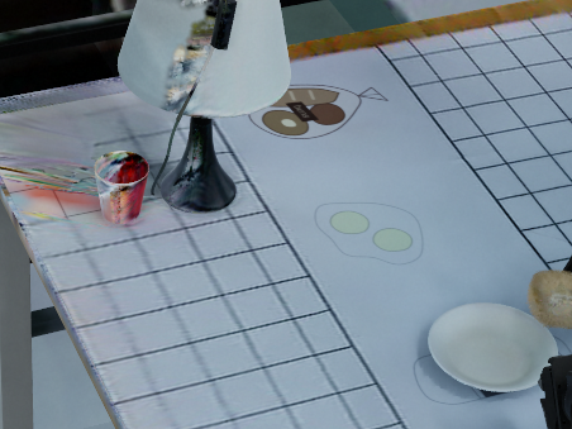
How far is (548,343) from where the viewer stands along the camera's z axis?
2329 mm

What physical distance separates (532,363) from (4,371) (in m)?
0.930

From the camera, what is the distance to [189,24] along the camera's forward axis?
7.527 ft

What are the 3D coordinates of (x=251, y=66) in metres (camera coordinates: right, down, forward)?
(-0.042, -0.180, 2.334)

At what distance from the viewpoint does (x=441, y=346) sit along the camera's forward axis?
232.2 cm

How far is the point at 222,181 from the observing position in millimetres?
2522

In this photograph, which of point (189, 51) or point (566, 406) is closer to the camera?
point (566, 406)

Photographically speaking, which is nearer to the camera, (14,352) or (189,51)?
(189,51)

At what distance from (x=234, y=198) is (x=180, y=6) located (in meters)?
0.343

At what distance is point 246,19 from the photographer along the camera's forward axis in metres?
2.304

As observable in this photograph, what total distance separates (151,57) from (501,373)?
1.871 ft

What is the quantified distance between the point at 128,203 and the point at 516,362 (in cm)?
53.5

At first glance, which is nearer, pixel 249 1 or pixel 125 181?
pixel 249 1

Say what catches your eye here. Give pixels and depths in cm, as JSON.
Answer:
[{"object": "table lamp", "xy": [238, 15], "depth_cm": 229.6}, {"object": "white plate", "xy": [470, 343], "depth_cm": 234.1}, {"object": "cup", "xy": [117, 192], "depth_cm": 243.9}]

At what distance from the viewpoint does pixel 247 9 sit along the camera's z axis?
2.300 meters

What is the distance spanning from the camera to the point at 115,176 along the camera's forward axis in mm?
2498

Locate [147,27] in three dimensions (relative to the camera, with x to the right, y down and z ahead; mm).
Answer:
(-168, -227, 2331)

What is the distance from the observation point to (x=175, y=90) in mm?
2333
